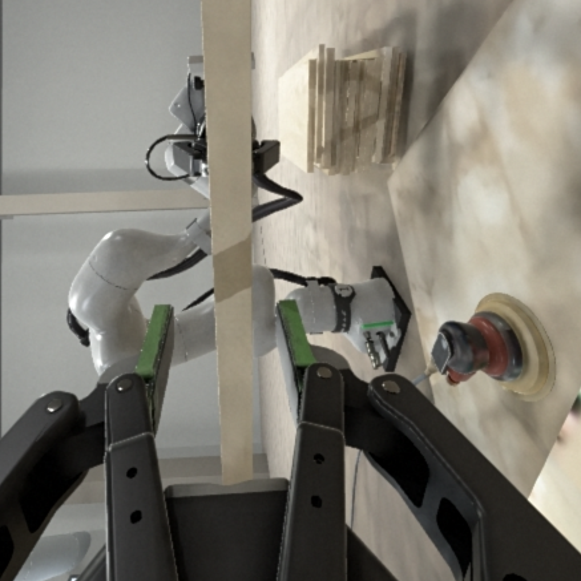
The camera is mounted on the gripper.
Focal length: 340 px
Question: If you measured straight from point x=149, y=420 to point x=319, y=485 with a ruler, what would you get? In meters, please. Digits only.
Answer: 0.047

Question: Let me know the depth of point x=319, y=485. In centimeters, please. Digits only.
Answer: 8.9

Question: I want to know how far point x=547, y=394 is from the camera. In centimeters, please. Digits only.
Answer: 52.1

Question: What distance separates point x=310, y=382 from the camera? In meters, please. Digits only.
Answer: 0.118

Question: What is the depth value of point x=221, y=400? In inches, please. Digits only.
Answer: 8.2

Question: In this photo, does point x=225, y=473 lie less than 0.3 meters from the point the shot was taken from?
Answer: yes

